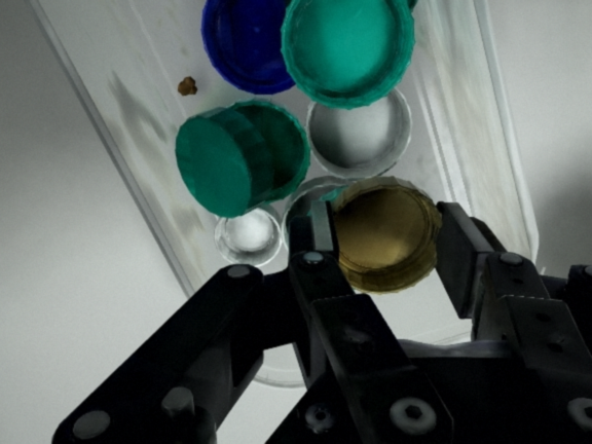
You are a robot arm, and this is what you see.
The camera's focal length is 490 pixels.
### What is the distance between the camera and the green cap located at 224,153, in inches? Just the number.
6.6

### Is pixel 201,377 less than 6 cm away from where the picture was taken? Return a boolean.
false

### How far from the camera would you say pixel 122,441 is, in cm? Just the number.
7.3

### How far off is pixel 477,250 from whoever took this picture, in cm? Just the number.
12.9

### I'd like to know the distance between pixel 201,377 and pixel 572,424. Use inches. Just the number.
2.5

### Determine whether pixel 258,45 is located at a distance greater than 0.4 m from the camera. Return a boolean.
false

